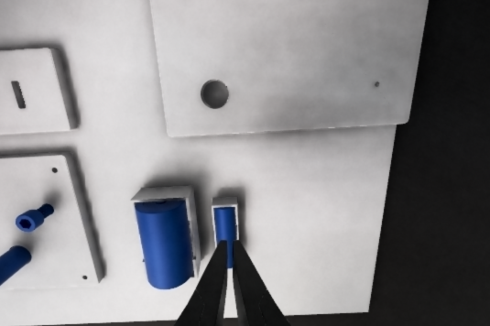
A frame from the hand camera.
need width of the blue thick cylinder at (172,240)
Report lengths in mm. 31 mm wide.
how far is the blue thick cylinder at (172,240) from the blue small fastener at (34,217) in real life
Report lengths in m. About 0.09 m.
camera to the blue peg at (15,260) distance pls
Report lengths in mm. I'd say 165 mm.
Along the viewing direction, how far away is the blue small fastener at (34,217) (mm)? Maybe 148 mm.
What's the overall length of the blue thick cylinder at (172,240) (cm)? Roughly 6 cm at its longest.
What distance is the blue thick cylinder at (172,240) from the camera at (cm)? It's 15 cm away.
